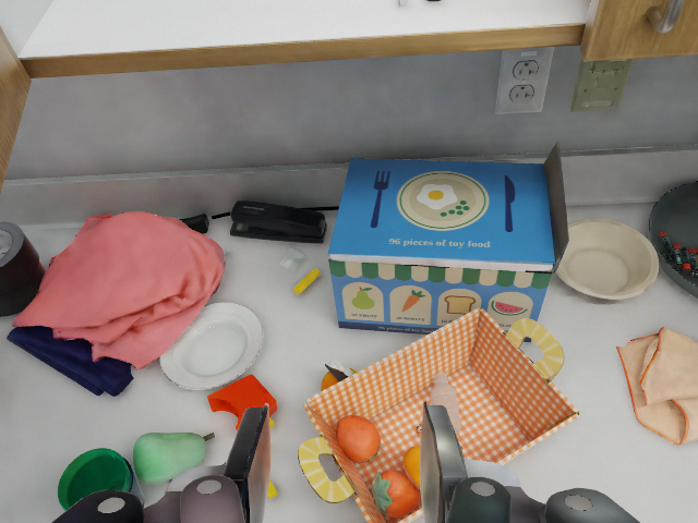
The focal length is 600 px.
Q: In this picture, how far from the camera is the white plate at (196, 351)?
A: 90 centimetres.
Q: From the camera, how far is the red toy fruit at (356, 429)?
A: 74 centimetres.
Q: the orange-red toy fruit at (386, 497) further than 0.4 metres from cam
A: Yes.
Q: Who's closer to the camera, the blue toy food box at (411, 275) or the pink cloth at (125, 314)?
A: The blue toy food box.
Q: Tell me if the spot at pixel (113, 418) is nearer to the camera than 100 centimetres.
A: Yes.
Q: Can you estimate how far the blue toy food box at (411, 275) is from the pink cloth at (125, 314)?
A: 44 centimetres.
